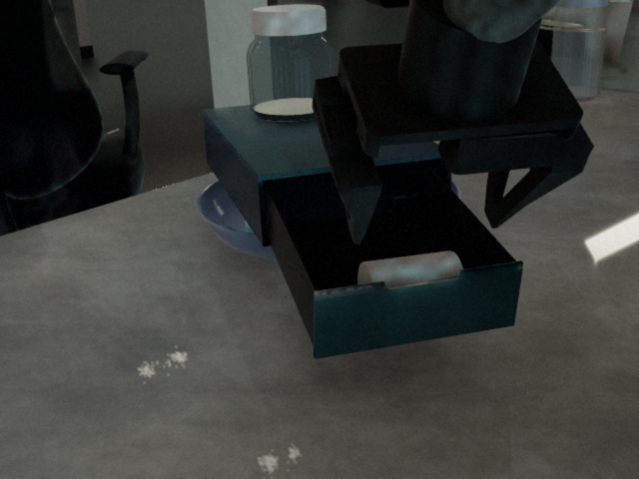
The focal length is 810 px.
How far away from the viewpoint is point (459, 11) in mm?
319

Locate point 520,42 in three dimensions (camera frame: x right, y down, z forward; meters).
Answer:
(0.083, -0.081, 0.331)

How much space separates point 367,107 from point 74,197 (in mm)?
1606

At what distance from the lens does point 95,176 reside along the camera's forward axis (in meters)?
1.886

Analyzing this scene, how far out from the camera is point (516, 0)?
0.307 m

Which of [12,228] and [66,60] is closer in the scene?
[66,60]

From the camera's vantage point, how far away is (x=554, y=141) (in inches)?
14.78

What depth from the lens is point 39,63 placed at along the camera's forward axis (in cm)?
163.7

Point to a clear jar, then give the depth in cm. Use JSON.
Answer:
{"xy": [304, 57], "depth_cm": 70.2}

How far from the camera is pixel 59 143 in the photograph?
168.3 centimetres

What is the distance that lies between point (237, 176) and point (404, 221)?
14.3 centimetres

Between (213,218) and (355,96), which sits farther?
(213,218)

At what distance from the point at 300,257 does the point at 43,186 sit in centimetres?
134.5

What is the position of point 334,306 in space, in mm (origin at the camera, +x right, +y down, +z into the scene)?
(9, 40, 472)

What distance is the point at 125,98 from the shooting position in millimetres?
1996

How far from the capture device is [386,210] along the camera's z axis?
2.142 feet

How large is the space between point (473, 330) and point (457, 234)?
9.1 cm

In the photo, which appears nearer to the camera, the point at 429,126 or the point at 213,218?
the point at 429,126
